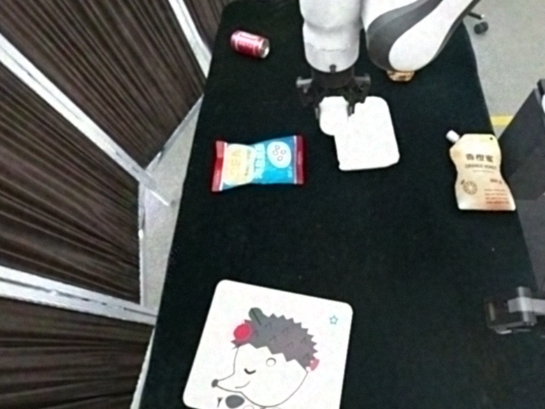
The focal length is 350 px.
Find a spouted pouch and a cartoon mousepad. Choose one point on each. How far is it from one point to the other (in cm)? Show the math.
Spouted pouch: pixel (476, 180), depth ≈ 72.7 cm
Cartoon mousepad: pixel (297, 379), depth ≈ 59.5 cm
Gap across the image ≈ 48.8 cm
Depth gap = 72.7 − 59.5 = 13.2 cm
Straight-line distance = √(gap across the image² + depth gap²) = √(48.8² + 13.2²) = 50.6 cm
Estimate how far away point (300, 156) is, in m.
0.800
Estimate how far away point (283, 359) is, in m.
0.611
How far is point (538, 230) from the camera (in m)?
1.259
